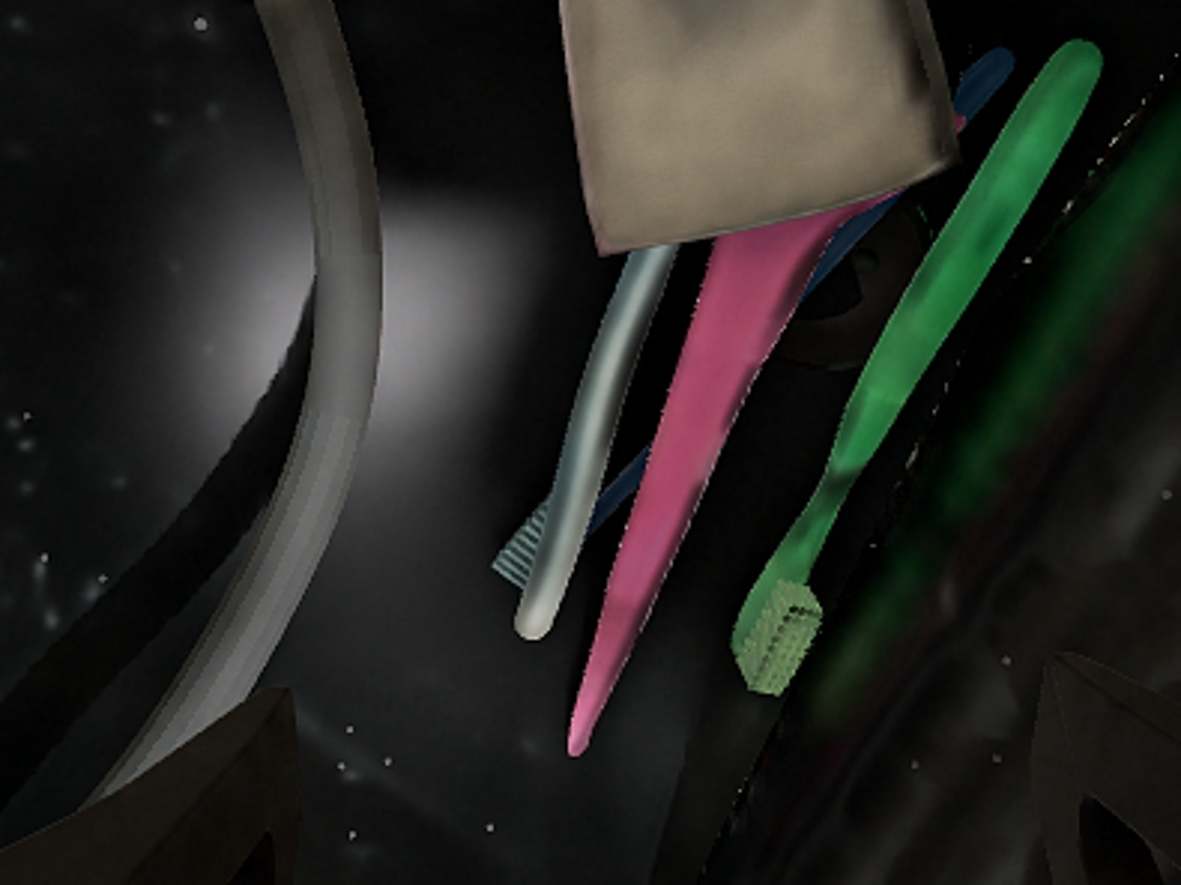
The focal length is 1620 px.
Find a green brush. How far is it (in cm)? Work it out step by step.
Pixel: (925, 306)
Endpoints: (747, 683), (1075, 39)
Apparent size = sqrt((1075 - 747)^2 + (683 - 39)^2) = 723 px
Physical size ≈ 17.3 cm
Depth = focal length * physical size / apparent size = 1620 * 17.3 / 723 = 38.8 cm
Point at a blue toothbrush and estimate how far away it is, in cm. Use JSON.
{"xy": [979, 76], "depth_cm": 36.1}
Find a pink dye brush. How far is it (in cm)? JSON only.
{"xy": [778, 264], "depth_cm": 38.0}
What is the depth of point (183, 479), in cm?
42.4
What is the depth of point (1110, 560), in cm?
30.1
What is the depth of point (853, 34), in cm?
33.1
